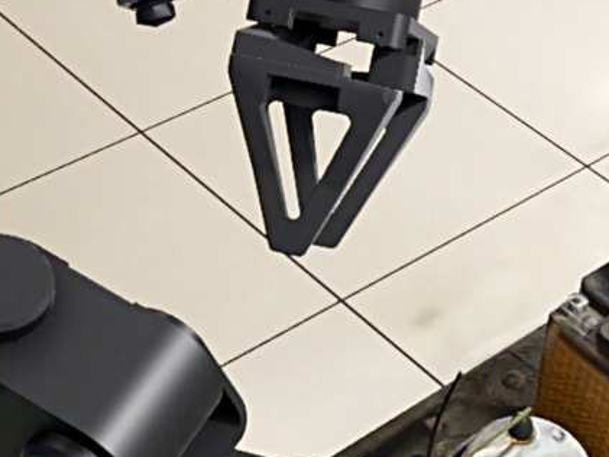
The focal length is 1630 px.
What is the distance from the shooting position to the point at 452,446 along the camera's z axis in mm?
1005

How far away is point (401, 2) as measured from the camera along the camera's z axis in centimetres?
66.5

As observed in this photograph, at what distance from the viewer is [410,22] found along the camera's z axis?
0.636 metres

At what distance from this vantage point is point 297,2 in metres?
0.639

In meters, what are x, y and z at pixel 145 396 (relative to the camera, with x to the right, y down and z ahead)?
(-0.058, 0.061, 0.592)

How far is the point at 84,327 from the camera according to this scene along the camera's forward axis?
602 millimetres

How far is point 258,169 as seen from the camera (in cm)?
65.2

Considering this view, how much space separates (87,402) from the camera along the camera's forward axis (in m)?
0.584

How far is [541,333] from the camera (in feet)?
3.559

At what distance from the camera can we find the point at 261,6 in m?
0.642
